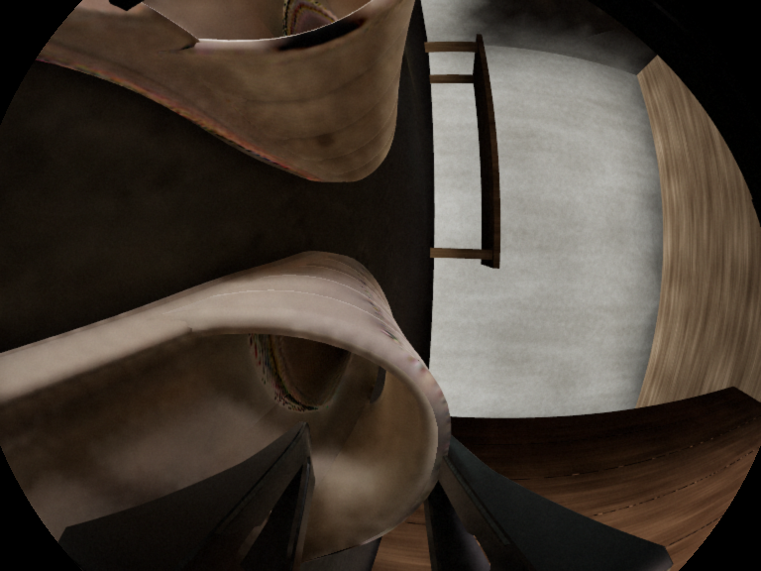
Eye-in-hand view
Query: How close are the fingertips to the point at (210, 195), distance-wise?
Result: 10.6 centimeters in a straight line.
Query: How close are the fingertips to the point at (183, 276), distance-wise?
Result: 8.5 centimeters in a straight line.
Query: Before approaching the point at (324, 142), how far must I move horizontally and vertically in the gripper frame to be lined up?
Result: Go 1.6 centimeters left and 10.1 centimeters up.
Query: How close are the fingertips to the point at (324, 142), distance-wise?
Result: 10.8 centimeters in a straight line.
